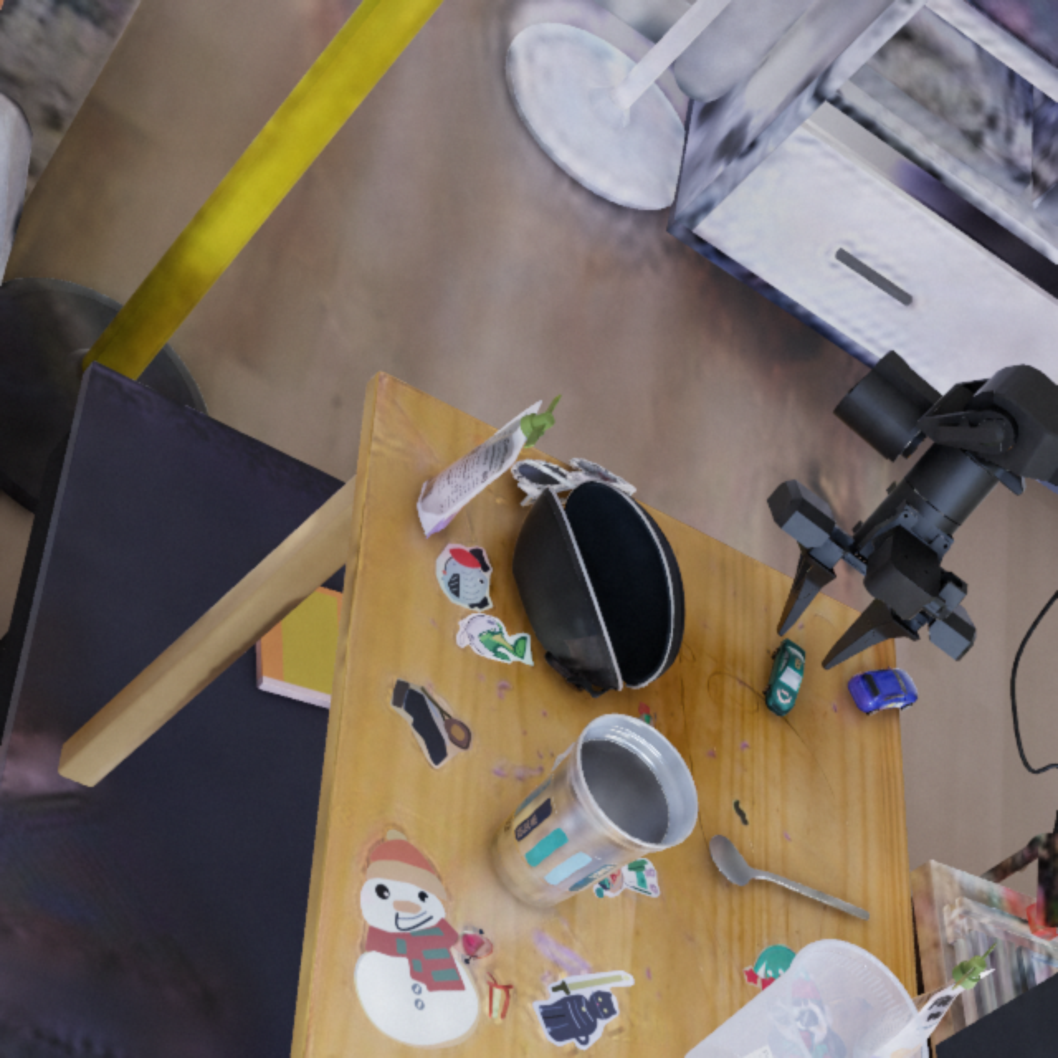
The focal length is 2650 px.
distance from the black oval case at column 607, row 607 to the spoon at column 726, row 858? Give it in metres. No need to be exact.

0.2 meters.

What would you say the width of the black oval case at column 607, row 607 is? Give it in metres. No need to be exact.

0.1 meters.

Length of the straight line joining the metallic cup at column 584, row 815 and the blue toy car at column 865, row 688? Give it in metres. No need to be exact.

0.5 meters.

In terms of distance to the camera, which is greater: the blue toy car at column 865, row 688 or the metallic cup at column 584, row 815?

The blue toy car.

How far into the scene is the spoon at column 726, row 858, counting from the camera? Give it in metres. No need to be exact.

1.9 meters.

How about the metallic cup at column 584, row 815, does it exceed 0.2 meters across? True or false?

False.

